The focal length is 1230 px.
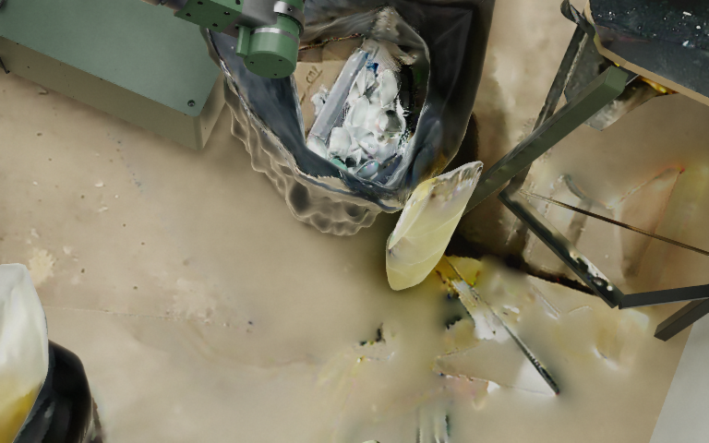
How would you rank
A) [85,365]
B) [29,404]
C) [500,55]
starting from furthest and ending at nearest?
[500,55] → [85,365] → [29,404]

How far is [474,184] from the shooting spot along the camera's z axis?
1848mm

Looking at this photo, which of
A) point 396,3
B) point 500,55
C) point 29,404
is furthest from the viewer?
point 500,55

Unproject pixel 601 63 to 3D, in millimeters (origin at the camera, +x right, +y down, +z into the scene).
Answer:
(419, -269, 2093)

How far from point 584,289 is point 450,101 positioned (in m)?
0.58

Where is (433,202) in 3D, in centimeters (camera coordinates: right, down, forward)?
(11.9, -2.8, 185.6)

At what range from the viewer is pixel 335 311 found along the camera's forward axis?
7.483ft

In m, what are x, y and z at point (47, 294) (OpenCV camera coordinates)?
(-0.558, 0.133, 2.242)

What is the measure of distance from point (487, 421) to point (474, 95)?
0.63 metres

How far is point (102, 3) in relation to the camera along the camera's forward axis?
6.957 ft

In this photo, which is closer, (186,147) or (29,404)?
(29,404)

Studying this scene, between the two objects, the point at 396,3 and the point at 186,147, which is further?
the point at 186,147

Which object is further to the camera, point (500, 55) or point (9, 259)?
point (500, 55)

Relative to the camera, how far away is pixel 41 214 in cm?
227.7

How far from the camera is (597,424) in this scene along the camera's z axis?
2272mm

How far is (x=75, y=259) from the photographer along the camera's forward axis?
7.421 ft

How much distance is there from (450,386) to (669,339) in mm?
430

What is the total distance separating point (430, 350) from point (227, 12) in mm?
1032

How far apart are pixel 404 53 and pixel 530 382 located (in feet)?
2.16

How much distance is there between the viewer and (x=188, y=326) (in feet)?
7.38

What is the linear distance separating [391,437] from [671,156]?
2.560ft

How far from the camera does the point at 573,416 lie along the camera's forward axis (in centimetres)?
227.1

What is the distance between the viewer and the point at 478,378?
89.49 inches
